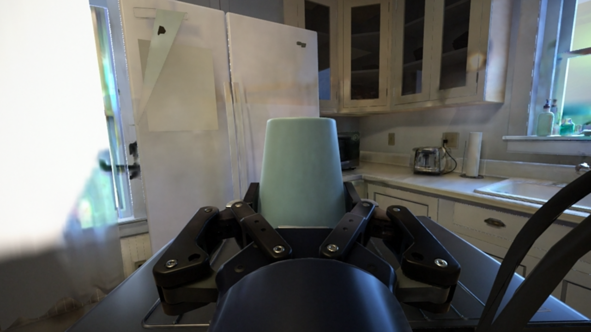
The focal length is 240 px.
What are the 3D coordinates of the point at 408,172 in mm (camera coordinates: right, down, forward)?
(862, 51, 1804)

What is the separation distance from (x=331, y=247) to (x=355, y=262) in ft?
0.04

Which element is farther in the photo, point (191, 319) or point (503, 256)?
point (503, 256)

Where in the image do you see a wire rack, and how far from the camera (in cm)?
[203, 325], 15.7 cm

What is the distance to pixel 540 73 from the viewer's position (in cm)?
143.1

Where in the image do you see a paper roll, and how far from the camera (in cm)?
[472, 171], 156.1 cm

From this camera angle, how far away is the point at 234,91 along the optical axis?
1.10 m

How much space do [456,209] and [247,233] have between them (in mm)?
1433

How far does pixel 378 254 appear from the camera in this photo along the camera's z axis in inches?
9.65

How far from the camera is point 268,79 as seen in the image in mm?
1192

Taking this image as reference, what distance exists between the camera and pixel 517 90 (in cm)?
145.4

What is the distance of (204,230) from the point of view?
0.14 meters

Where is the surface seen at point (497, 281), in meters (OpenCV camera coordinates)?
(0.058, 0.033, 0.068)

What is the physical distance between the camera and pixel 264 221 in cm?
13.5

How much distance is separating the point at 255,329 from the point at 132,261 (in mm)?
2042

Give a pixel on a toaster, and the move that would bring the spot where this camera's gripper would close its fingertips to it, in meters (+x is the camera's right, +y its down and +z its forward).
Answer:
(425, 157), offset (0.896, -0.083, 1.437)

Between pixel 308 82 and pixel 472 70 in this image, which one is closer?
pixel 308 82

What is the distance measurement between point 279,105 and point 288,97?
7.5 cm

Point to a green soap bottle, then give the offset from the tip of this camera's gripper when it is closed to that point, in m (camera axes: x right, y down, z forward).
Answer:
[544,122], offset (1.406, -0.267, 1.130)

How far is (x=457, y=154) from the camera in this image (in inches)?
70.28

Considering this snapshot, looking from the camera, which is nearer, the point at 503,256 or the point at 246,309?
the point at 246,309
